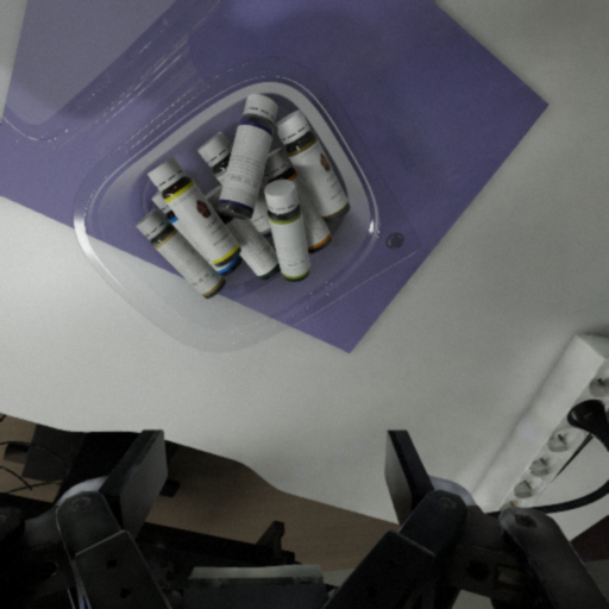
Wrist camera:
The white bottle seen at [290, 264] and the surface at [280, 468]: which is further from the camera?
The surface at [280, 468]
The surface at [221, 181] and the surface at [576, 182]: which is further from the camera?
The surface at [576, 182]
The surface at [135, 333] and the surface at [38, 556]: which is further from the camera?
The surface at [135, 333]
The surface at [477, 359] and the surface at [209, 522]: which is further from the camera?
The surface at [209, 522]
